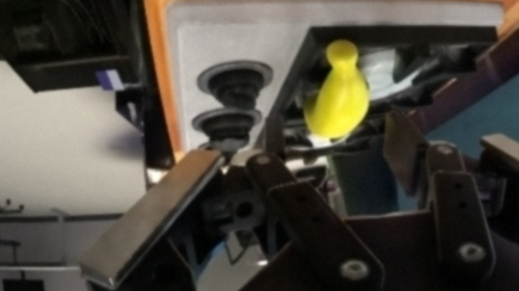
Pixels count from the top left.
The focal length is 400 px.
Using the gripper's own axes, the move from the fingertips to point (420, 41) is 6.3 cm to the right, 2.6 cm up and 6.4 cm forward.
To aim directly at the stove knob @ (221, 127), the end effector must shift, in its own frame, down.
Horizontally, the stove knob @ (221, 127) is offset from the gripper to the left.
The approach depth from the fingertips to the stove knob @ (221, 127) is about 12.9 cm.
